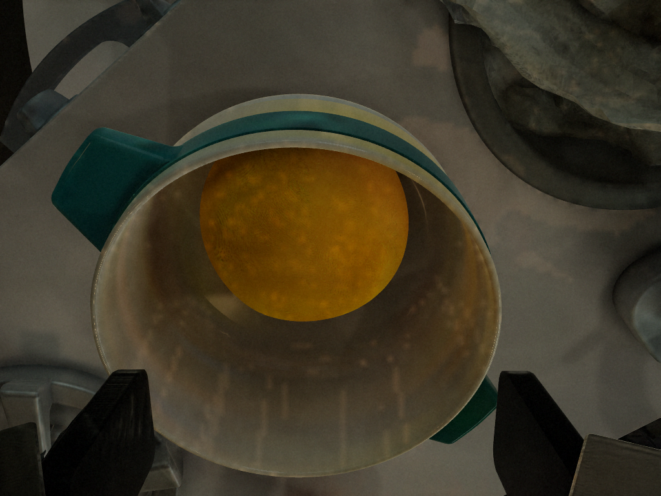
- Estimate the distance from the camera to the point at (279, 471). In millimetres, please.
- Around 209 mm.
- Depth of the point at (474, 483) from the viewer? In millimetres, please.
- Around 339 mm.
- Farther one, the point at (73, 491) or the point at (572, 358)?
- The point at (572, 358).
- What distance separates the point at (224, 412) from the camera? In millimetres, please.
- Around 224 mm.
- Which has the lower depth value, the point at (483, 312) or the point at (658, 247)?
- The point at (483, 312).
